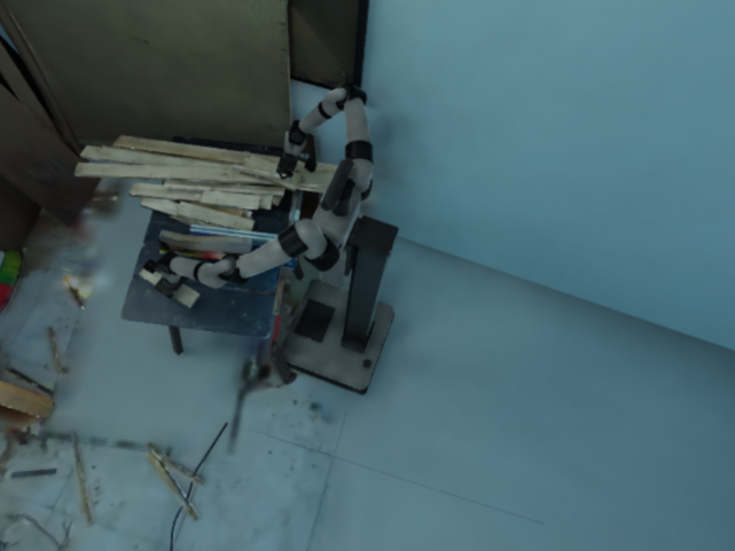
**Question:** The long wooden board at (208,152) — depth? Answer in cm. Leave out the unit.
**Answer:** 229

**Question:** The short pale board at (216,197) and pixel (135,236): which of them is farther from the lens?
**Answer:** pixel (135,236)

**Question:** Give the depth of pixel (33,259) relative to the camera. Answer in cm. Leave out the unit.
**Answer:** 286

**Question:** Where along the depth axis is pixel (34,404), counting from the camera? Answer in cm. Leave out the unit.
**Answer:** 243

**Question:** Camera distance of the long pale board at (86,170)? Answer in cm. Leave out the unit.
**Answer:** 217

